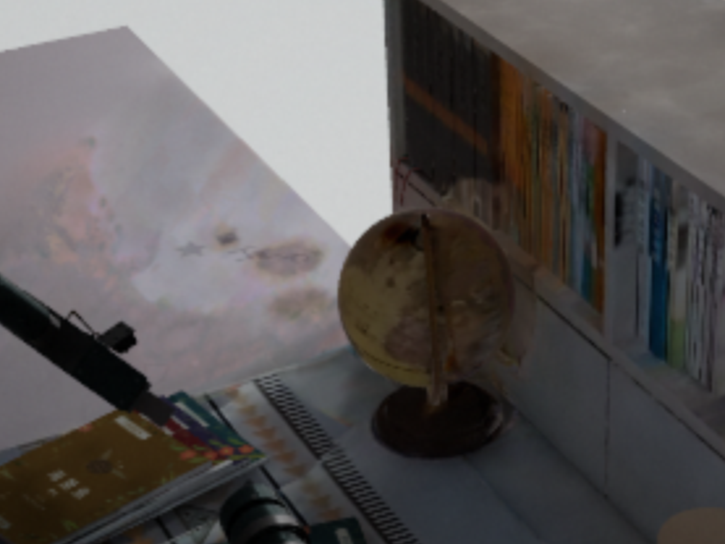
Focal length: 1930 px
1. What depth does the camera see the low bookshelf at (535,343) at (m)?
2.13
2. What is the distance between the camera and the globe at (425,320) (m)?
2.02
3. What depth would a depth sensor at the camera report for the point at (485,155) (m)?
2.15
